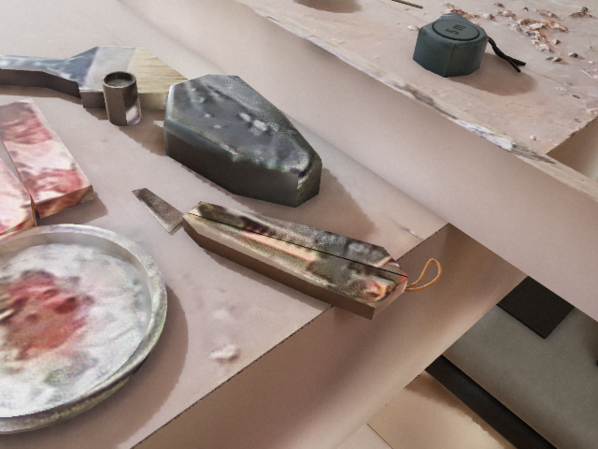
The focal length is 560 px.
depth of the small grey-brown cylinder at (123, 112)
Measure in cm. No need to be exact. Number only.

50

depth of the dark grey faceted block at (239, 160)
Measure in cm. No need to be exact. Number only.

43

depth of the dark grey tape measure at (447, 56)
Measure in cm. No need to be exact. Number only.

61

